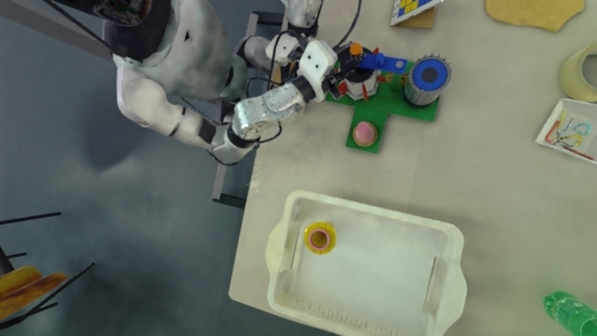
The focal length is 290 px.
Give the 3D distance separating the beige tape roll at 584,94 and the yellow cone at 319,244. 59.4 cm.
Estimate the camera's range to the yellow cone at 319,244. 59.2 cm.
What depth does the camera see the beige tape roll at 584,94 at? 56.5 cm.
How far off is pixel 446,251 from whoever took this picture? 58.6 cm.
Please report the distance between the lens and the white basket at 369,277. 64.8 cm.
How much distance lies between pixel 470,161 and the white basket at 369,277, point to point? 34.0 cm.
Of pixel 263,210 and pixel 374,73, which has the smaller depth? Pixel 374,73.
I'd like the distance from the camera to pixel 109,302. 185.4 cm.
